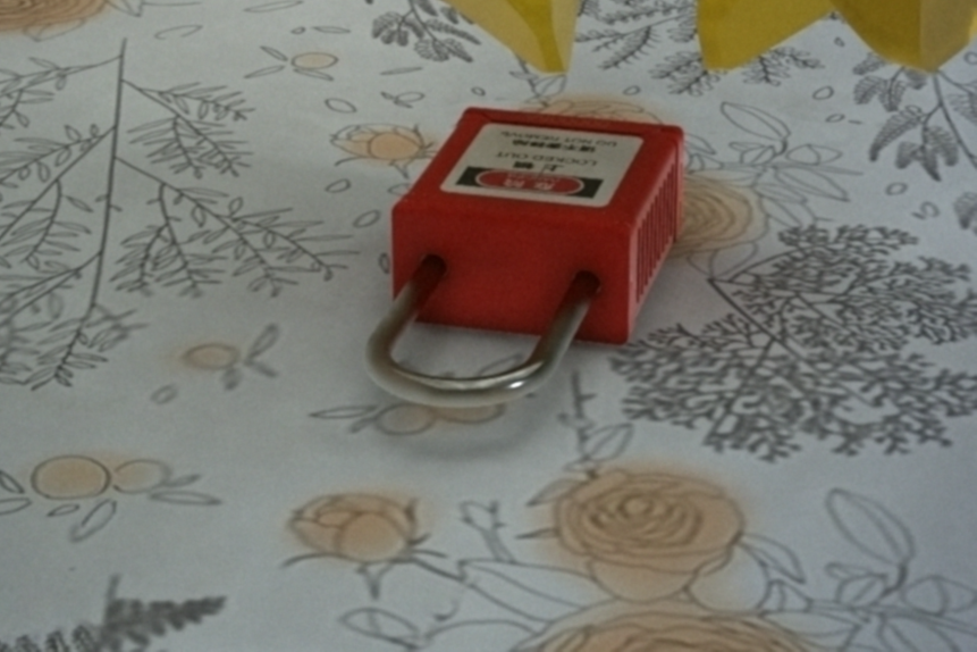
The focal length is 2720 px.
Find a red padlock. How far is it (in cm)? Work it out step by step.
Position in the image: (536, 245)
Opposite edges: (391, 250), (656, 274)
Size in the image = sqrt((656 - 391)^2 + (274 - 250)^2) = 266 px
Physical size ≈ 4.3 cm
Distance = focal length * physical size / size in the image = 2720 * 4.3 / 266 = 44.0 cm
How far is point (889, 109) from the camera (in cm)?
51.9
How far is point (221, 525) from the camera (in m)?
0.378
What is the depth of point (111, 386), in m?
0.417
